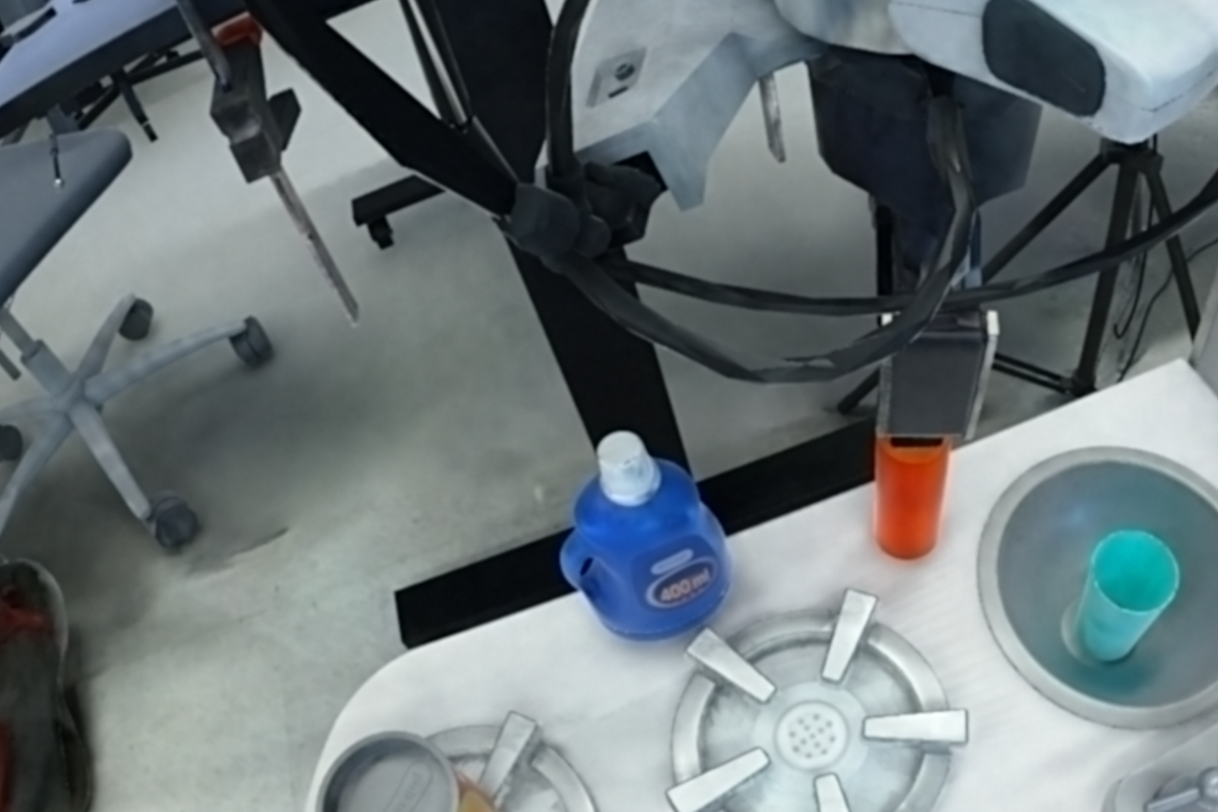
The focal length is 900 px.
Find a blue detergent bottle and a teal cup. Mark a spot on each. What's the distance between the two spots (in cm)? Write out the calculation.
Blue detergent bottle: pixel (656, 587), depth ≈ 40.6 cm
Teal cup: pixel (1132, 603), depth ≈ 44.0 cm
Offset in the image plane ≈ 27.4 cm
Depth offset = 44.0 - 40.6 = 3.4 cm
Straight-line distance = √(offset in the image plane² + depth offset²) = √(27.4² + 3.4²) = 27.6 cm
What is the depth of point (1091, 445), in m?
0.452
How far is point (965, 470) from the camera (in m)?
0.464
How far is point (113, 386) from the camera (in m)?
1.282
